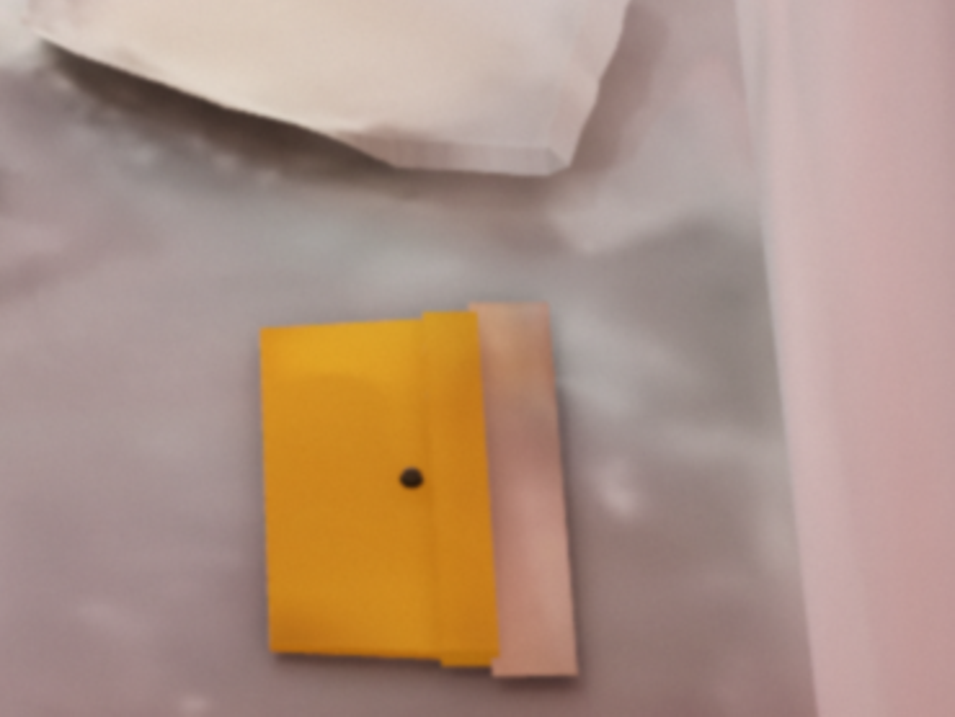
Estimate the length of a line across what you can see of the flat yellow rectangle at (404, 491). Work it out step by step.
Physical size ≈ 11.6 cm
Edges: (266, 496), (562, 487)
Size in pixels = √((562 − 266)² + (496 − 487)²) = 296 px
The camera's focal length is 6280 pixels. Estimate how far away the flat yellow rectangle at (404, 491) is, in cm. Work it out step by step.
Depth = focal length × physical size ÷ size in pixels = 6280 × 11.6 ÷ 296 = 246.1 cm
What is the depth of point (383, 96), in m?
2.573
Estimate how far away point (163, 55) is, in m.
2.604
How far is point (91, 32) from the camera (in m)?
2.621
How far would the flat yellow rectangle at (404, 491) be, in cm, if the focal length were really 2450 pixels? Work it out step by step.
Depth = focal length × physical size ÷ size in pixels = 2450 × 11.6 ÷ 296 = 96.0 cm
